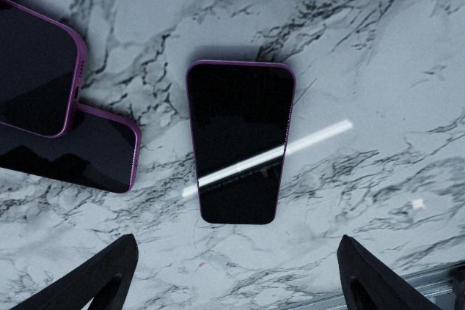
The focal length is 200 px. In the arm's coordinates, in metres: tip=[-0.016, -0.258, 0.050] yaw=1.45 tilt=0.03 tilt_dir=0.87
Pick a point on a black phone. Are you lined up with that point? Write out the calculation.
Black phone: pixel (249, 140)
Spot straight below the gripper: (239, 160)
Gap right in the image ≈ 0.007 m
Gap up in the image ≈ 0.018 m
Image right, in the arm's axes = (cos(yaw), sin(yaw)) = (cos(1.45), sin(1.45)) = (0.121, 0.993)
Image up, in the arm's axes = (-sin(yaw), cos(yaw)) = (-0.993, 0.121)
Move = gap right × image right + gap up × image up = 0.007 × (0.121, 0.993) + 0.018 × (-0.993, 0.121) = (-0.017, 0.009) m
Goal = tip + move = (-0.016, -0.258) + (-0.017, 0.009) = (-0.033, -0.249) m
Distance to move = √((-0.017)² + 0.009²) = 0.019 m
Lined up (within 0.02 m)? 0.019 < 0.02, so yes
